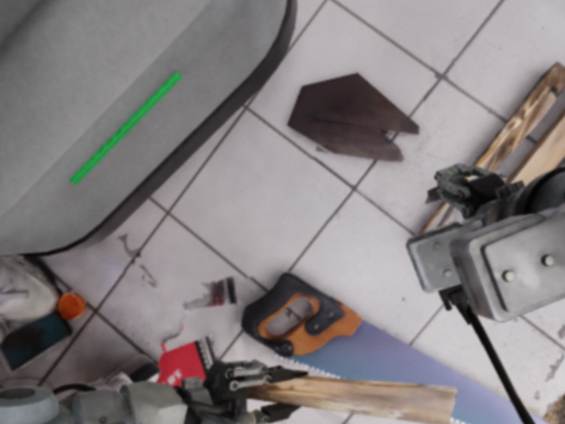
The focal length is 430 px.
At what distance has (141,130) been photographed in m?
0.472

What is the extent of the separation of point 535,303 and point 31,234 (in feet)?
1.607

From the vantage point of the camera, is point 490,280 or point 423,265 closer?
point 490,280

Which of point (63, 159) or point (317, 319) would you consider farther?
point (317, 319)

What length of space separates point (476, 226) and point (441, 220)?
0.965ft

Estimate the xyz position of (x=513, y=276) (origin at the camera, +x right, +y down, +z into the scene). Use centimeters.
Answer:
(10.3, 2.9, 18.7)

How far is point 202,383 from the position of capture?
0.442 m

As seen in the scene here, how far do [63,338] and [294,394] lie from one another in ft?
1.269

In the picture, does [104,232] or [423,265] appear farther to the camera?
[104,232]

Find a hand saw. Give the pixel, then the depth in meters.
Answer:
(313, 336), 0.599 meters

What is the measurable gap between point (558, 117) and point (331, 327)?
0.419 meters

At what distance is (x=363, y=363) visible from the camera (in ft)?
1.956

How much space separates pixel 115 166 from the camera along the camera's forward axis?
492mm

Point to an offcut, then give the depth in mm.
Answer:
[424, 397], 456 mm

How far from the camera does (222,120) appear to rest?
58.8cm

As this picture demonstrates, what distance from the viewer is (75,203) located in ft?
1.620

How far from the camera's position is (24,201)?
0.440 m

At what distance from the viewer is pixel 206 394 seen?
0.425 m

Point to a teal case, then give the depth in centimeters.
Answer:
[22, 340], 67.5 centimeters

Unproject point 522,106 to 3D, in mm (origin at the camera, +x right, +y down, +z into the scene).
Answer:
(316, -138, 557)
